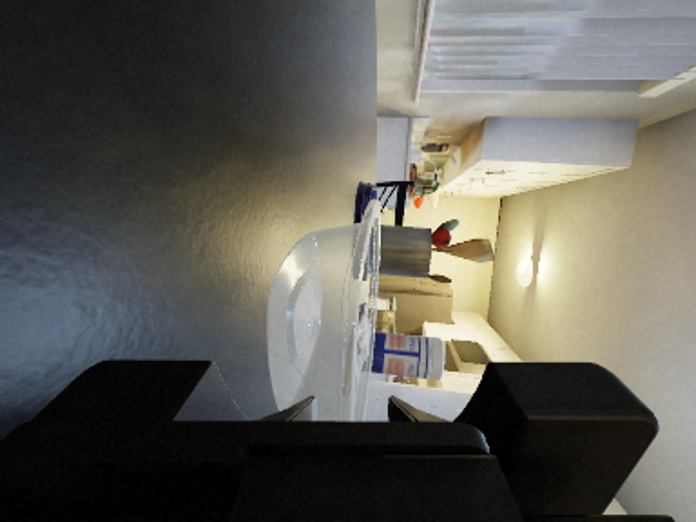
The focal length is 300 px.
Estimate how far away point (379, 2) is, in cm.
100.2
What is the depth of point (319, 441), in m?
0.04
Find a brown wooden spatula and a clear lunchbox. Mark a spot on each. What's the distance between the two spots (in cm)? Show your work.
Brown wooden spatula: pixel (466, 251), depth ≈ 70.4 cm
Clear lunchbox: pixel (309, 350), depth ≈ 16.1 cm
Offset in the image plane ≈ 28.9 cm
Depth offset = 70.4 − 16.1 = 54.3 cm
Straight-line distance = √(offset in the image plane² + depth offset²) = √(28.9² + 54.3²) = 61.5 cm
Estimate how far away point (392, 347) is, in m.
0.74
